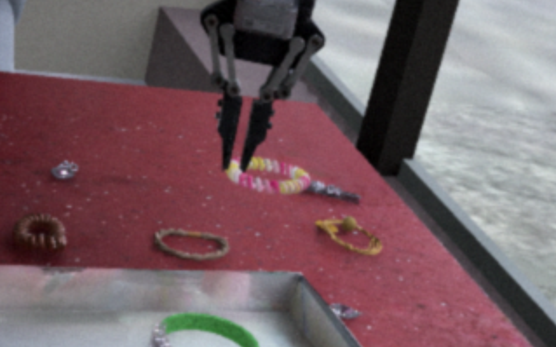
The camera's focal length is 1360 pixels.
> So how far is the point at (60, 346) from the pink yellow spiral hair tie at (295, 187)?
I get 21.4 centimetres.
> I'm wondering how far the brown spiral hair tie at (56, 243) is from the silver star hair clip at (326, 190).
approx 30.9 centimetres
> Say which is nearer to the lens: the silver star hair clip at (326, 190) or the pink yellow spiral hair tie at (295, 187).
The closer one is the pink yellow spiral hair tie.
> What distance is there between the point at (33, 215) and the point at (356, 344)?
approx 28.9 centimetres
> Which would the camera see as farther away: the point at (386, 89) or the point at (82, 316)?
The point at (386, 89) is more distant.
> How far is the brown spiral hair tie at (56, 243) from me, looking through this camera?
Depth: 105.9 centimetres.
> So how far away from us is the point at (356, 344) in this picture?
Estimated at 95.3 centimetres.
